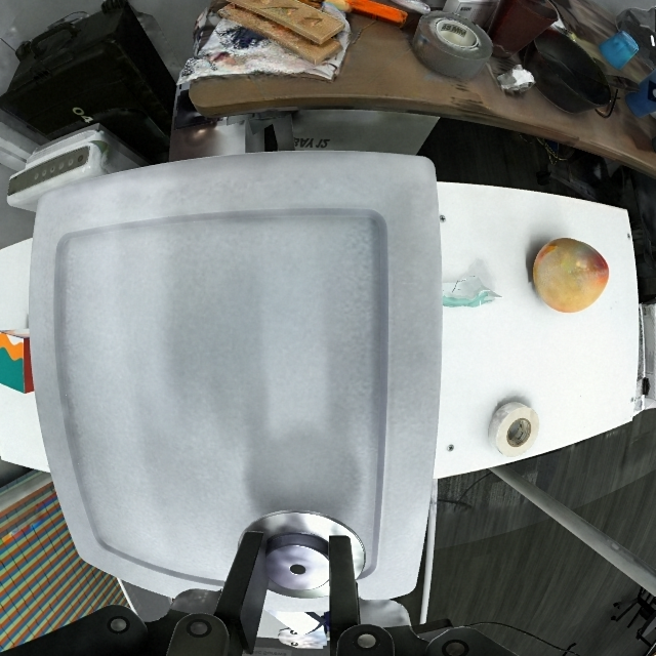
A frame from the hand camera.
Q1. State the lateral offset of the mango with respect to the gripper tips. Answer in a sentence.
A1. Seen from the wrist camera, the mango is offset from the fingertips by 9.1 inches right.

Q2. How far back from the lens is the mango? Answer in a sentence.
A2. The range from the camera to the mango is 8.5 inches.

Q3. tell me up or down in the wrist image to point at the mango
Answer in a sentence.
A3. As shown by the wrist cam, the gripper reaches the mango in aim by moving up.

